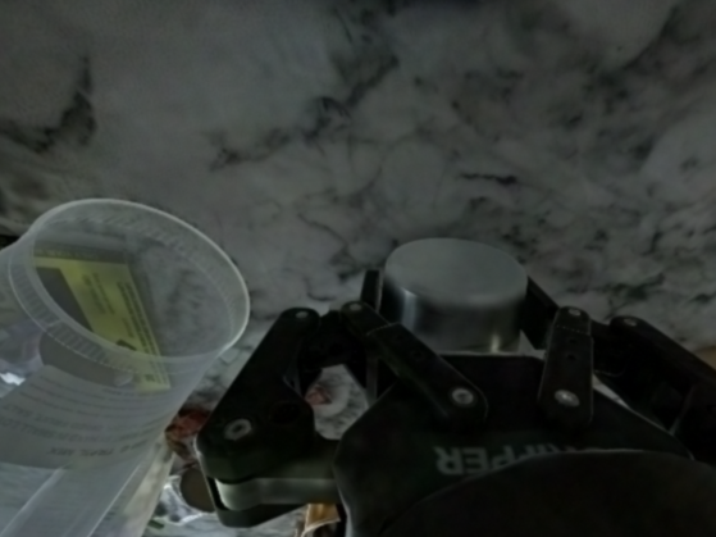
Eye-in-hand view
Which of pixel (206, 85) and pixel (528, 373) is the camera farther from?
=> pixel (206, 85)
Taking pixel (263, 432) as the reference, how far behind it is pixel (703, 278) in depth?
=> roughly 104 mm
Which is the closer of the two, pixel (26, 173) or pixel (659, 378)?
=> pixel (659, 378)
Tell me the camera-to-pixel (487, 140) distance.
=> roughly 151 mm
